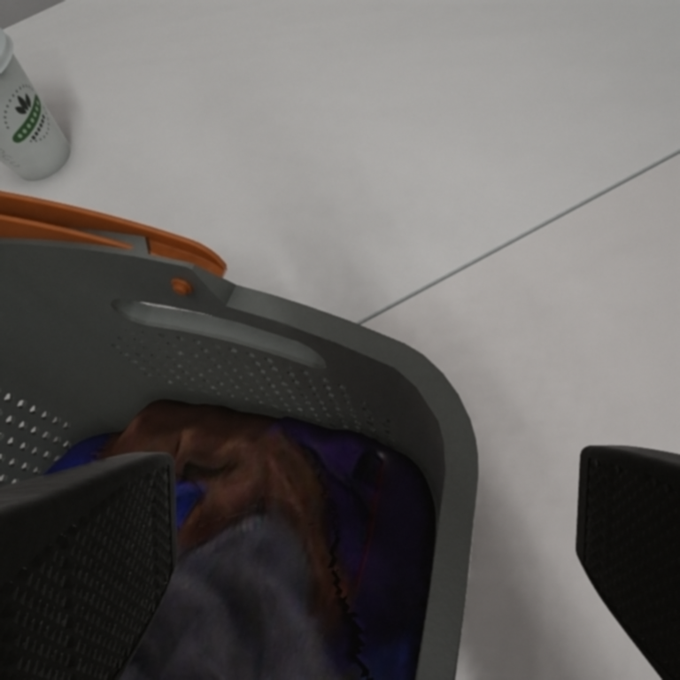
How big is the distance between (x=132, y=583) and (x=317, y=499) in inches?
8.56

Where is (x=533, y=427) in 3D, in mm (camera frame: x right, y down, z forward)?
(125, 56, 347)

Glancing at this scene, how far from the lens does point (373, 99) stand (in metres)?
0.504

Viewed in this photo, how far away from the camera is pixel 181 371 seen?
0.328 metres

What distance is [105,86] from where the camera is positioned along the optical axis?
0.581m

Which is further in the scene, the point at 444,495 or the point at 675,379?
the point at 675,379

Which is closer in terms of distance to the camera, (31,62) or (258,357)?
(258,357)

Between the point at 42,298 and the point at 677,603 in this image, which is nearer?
the point at 677,603

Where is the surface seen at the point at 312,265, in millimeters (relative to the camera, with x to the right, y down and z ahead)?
(-22, -60, 432)

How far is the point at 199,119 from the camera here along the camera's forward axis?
1.746 ft

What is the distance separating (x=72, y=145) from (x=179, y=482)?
42.0cm

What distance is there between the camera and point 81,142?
546 millimetres

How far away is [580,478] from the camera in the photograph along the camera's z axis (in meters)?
0.091

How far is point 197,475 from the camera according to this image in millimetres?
292

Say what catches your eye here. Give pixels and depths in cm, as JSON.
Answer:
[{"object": "purple cloth", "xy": [365, 490], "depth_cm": 28.5}, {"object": "brown towel", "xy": [251, 449], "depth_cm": 30.0}]

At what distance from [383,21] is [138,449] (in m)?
0.490

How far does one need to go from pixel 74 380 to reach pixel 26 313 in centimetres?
6.5

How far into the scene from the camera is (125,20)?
2.068 feet
